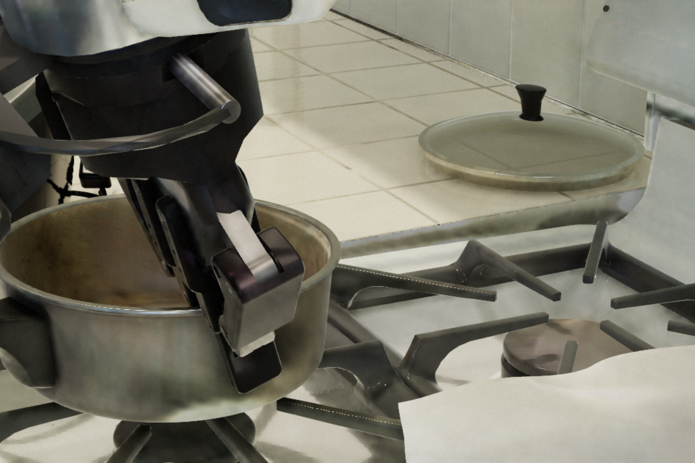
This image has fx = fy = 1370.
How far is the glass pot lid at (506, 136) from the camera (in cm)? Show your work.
Real size ≈ 16.9 cm
Opposite edges: (420, 132), (641, 143)
Size in the image = √((641 − 420)² + (143 − 132)²) = 221 px
Distance = focal length × real size / size in the image = 1370 × 16.9 / 221 = 104.8 cm
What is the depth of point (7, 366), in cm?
59.1
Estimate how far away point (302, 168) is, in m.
1.024
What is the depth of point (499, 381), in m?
0.650
